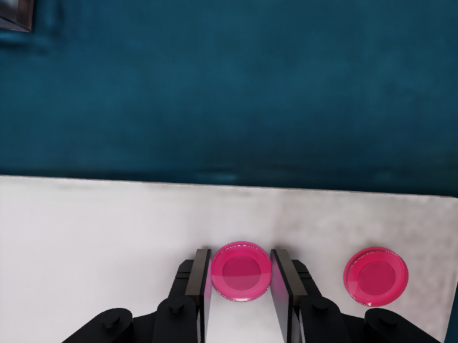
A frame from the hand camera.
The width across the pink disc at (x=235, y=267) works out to 0.028 meters.
